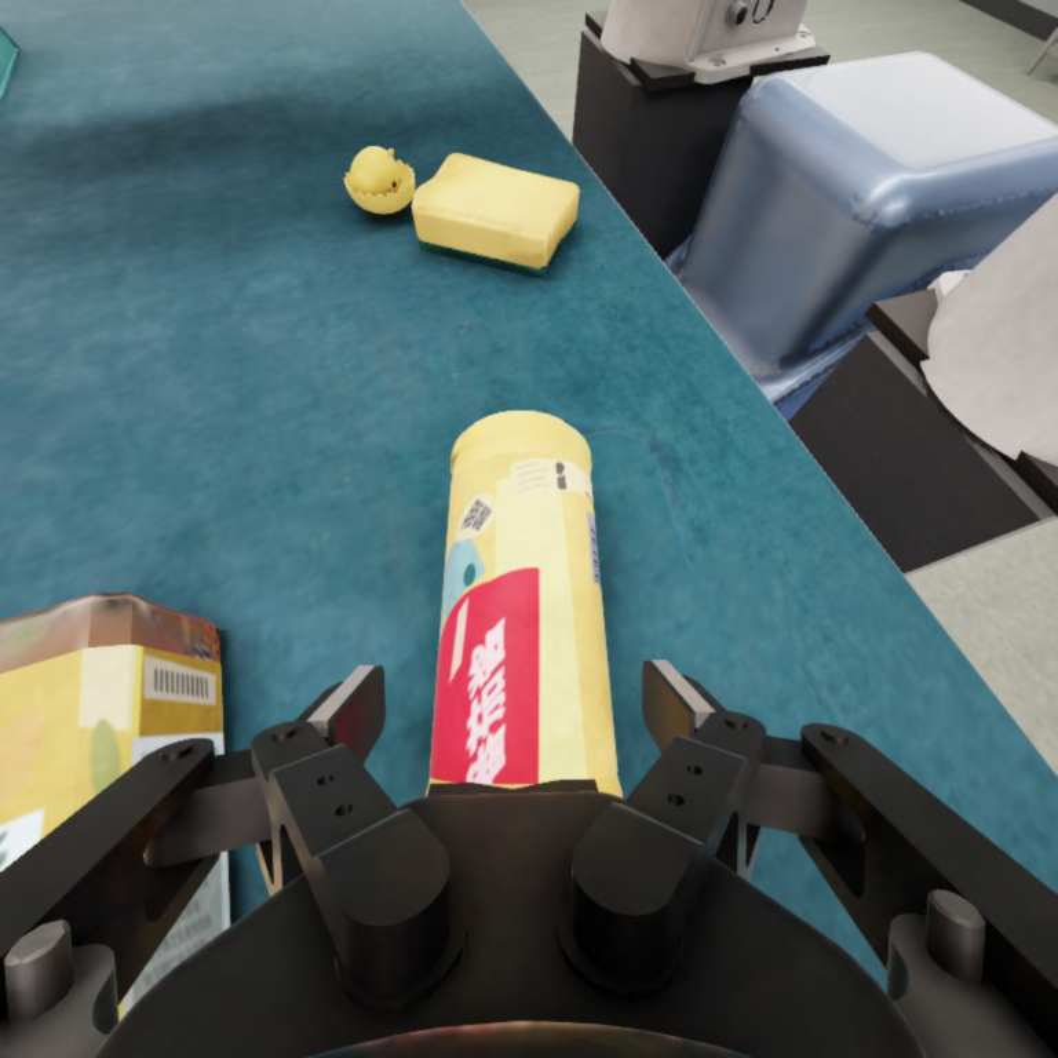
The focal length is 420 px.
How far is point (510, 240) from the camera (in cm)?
26.4
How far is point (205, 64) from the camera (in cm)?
41.0
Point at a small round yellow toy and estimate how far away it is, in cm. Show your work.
Location: (374, 170)
Opposite edges: (349, 171), (399, 171)
Apparent span = 399 - 349 = 50 px
Physical span ≈ 3.3 cm
Distance from the camera = focal length × physical span / apparent span = 420 × 3.3 / 50 = 27.7 cm
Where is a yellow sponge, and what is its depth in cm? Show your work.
Location: (517, 211)
Opposite edges: (413, 195), (572, 233)
Apparent span = √((572 - 413)² + (233 - 195)²) = 163 px
Physical span ≈ 10.9 cm
Distance from the camera = focal length × physical span / apparent span = 420 × 10.9 / 163 = 28.1 cm
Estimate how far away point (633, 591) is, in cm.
19.0
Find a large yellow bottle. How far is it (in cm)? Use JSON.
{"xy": [511, 699], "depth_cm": 11.4}
